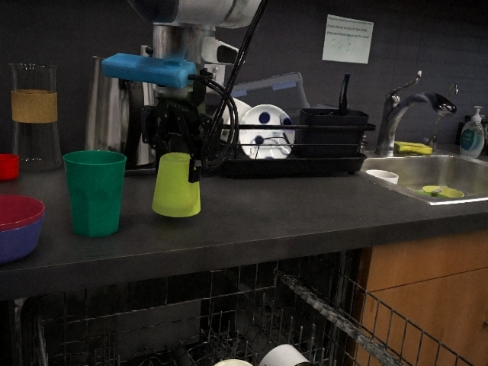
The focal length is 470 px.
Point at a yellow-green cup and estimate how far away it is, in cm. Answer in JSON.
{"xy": [181, 202], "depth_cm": 71.5}
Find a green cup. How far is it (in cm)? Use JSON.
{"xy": [85, 183], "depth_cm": 64.7}
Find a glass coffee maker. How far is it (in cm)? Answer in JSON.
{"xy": [27, 144], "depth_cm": 95.7}
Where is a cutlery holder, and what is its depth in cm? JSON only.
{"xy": [352, 118], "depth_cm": 108.4}
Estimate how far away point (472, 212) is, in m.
0.95
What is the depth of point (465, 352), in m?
1.12
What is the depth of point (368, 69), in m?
1.50
